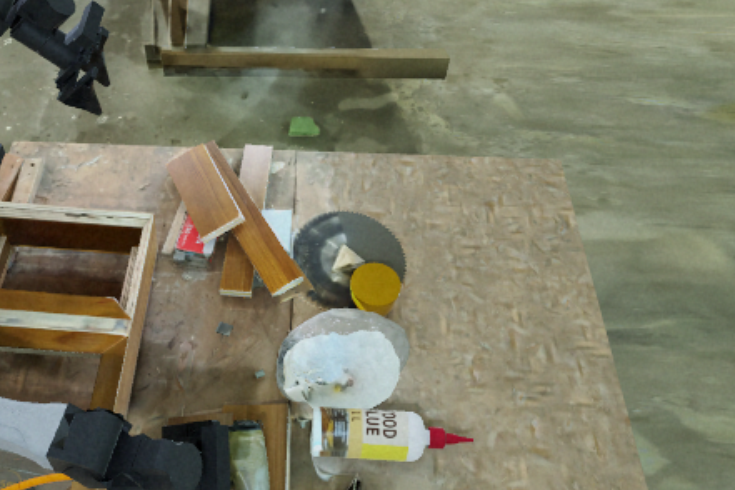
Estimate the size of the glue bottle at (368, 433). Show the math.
Actual size: about 19.0 cm
Edges: (311, 431), (429, 437)
Size in the image = sqrt((429 - 311)^2 + (437 - 431)^2) = 118 px
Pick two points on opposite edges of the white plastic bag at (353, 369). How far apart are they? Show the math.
Actual size: about 18.2 cm
Edges: (283, 369), (397, 369)
Size in the image = 397 - 283 = 114 px
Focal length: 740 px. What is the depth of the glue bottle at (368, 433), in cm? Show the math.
Distance = focal length * actual size / size in the image = 740 * 19.0 / 118 = 119.2 cm
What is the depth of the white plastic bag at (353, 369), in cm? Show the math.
Distance = focal length * actual size / size in the image = 740 * 18.2 / 114 = 118.1 cm
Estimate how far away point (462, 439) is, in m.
1.183
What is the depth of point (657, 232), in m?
2.521
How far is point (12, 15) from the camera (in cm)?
123.3
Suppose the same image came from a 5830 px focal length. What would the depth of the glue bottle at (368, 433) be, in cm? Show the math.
Distance = focal length * actual size / size in the image = 5830 * 19.0 / 118 = 938.7 cm
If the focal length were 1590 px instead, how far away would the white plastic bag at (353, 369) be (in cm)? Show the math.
Distance = focal length * actual size / size in the image = 1590 * 18.2 / 114 = 253.8 cm
